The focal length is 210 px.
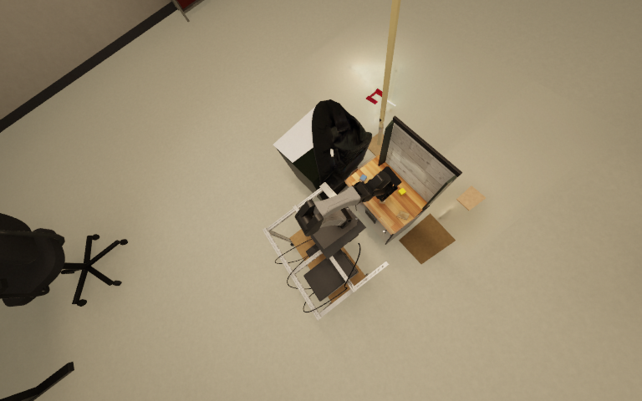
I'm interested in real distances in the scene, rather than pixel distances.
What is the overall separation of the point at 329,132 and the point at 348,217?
2.048 ft

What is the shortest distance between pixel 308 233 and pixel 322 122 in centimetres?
86.1

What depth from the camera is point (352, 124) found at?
134.6 cm

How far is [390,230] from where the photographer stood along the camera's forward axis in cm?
108.9

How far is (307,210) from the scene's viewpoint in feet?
2.549

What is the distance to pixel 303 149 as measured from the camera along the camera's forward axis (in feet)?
4.575

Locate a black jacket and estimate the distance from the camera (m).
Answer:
[338,154], 1.287 m

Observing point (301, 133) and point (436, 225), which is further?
point (436, 225)

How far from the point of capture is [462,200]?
1.567 meters

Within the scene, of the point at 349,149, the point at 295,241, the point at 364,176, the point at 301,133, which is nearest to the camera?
the point at 364,176

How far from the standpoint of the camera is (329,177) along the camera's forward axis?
1341 mm

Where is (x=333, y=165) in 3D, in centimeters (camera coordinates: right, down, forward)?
(7.7, -20.7, 127.5)

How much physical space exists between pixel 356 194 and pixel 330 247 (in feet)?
1.205

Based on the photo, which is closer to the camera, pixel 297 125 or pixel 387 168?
pixel 387 168

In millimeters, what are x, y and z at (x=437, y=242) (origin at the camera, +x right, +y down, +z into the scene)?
(827, 299, 1516)

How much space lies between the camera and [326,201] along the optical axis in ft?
2.595

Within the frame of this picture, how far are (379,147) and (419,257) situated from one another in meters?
0.930

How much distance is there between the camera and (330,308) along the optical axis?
1.016 metres
